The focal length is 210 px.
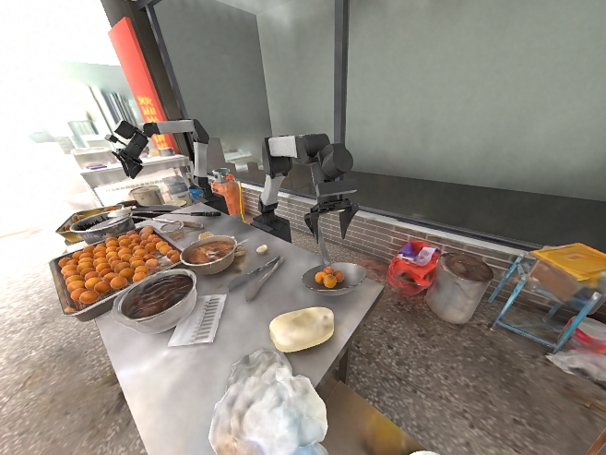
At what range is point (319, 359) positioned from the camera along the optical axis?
1.490 ft

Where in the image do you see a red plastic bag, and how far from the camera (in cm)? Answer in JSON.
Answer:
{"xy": [416, 269], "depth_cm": 141.0}

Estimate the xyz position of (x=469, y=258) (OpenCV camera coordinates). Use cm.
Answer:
(114.2, 21.7, 133.5)

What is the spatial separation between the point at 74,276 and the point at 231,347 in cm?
59.7

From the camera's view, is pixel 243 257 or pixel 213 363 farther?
pixel 243 257

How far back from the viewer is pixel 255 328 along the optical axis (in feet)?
1.770

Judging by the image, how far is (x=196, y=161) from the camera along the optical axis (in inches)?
51.48

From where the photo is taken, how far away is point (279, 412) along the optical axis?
325 millimetres

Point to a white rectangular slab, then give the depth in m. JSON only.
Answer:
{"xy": [202, 326], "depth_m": 0.552}

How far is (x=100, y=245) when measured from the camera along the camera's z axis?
86.9cm

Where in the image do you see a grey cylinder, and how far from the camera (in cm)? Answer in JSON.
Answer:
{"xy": [471, 279], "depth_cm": 117.1}

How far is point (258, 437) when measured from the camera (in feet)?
0.995

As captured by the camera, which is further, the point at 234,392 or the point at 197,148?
the point at 197,148

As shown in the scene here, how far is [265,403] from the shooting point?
0.343 meters

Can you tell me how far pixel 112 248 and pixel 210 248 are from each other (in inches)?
15.63

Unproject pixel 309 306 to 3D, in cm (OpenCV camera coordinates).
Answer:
(2.0, 22.9, 58.3)

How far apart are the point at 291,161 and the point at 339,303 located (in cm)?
51.2

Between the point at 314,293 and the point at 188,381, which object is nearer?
the point at 188,381

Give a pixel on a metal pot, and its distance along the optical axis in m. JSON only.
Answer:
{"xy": [117, 230], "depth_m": 0.951}

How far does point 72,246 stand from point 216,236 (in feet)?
2.259

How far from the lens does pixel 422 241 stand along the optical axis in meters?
1.600
